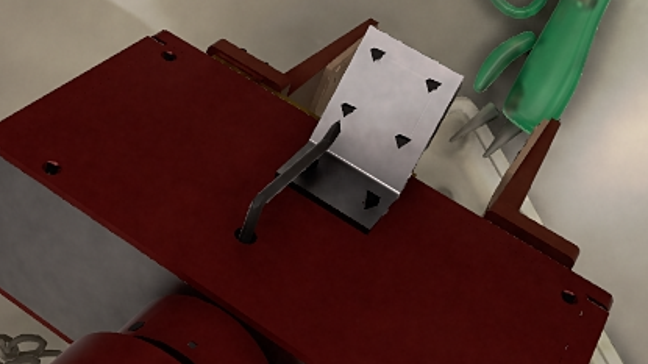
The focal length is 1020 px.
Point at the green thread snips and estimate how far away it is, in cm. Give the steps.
Position in the image: (584, 0)
Edge pixels: (503, 43), (579, 81)
Size in pixels = √((579 - 503)² + (81 - 43)²) = 85 px
True size ≈ 3.2 cm
Distance = focal length × true size / size in pixels = 1020 × 3.2 / 85 = 38.4 cm
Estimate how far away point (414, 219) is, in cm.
25.4
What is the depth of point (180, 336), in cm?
20.7
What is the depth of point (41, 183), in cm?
22.9
